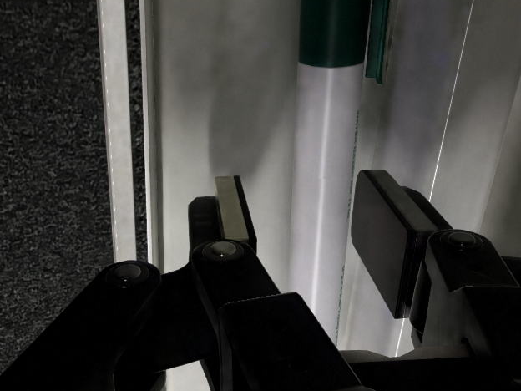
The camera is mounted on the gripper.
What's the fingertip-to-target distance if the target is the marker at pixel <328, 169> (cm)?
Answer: My estimate: 1.5 centimeters.
